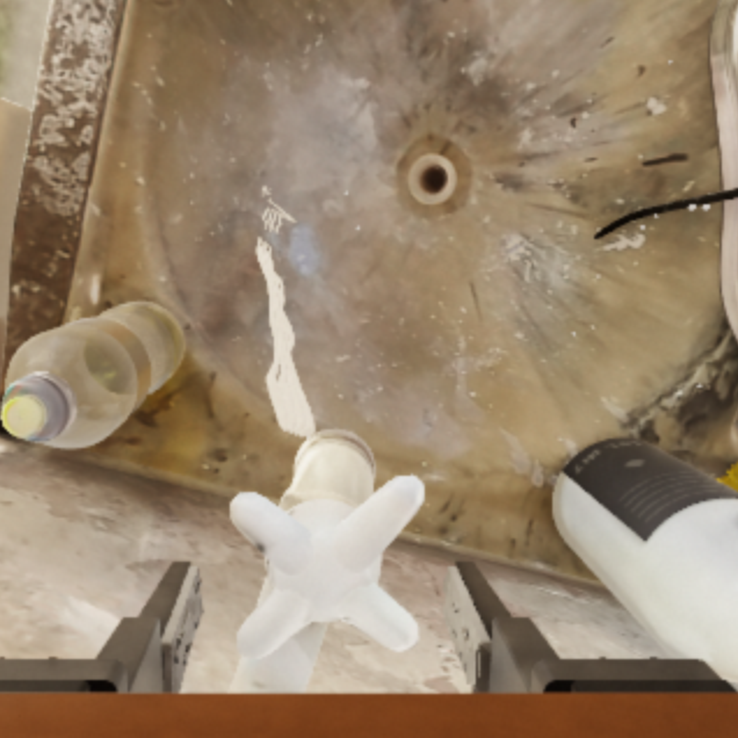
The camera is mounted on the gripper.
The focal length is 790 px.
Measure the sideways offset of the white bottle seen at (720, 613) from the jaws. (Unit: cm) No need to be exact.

19 centimeters right.

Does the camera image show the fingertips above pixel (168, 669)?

Yes.

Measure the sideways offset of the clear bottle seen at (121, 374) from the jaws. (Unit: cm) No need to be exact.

9 centimeters left.

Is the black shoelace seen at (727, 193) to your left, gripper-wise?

No.

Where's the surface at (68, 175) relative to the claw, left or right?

Left.

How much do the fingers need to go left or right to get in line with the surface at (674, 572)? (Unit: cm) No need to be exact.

18 centimeters right.

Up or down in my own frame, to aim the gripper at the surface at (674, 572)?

Down.

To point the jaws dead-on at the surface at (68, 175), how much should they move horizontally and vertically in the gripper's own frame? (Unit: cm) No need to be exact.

15 centimeters left, 13 centimeters up.

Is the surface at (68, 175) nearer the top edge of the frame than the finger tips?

Yes.

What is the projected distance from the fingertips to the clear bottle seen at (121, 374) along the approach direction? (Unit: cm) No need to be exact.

18 centimeters.

